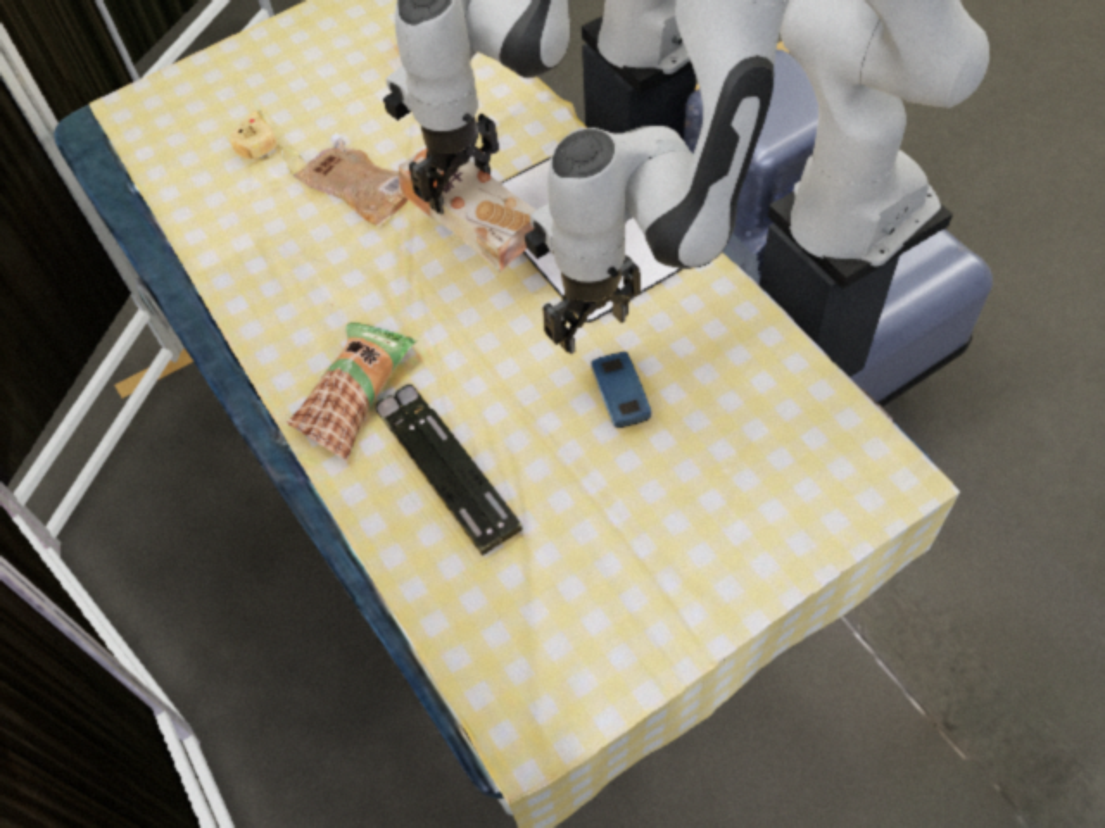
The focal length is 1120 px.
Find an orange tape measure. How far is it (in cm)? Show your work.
Position in the image: (256, 144)
Edges: (233, 149), (270, 126)
Apparent size = sqrt((270 - 233)**2 + (149 - 126)**2) = 44 px
Physical size ~ 7.0 cm
Depth = focal length * physical size / apparent size = 1120 * 7.0 / 44 = 178.2 cm
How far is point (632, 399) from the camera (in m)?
1.496
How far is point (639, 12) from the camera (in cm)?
176.0
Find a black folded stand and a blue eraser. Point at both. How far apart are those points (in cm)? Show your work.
Black folded stand: pixel (430, 444), depth ~ 148.4 cm
Blue eraser: pixel (613, 380), depth ~ 151.4 cm
Offset in the image plane ~ 25.9 cm
Depth offset = 151.4 - 148.4 = 3.0 cm
Distance = sqrt(offset in the image plane**2 + depth offset**2) = sqrt(25.9**2 + 3.0**2) = 26.1 cm
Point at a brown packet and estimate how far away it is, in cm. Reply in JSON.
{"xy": [370, 185], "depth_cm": 174.1}
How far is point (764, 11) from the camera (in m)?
1.091
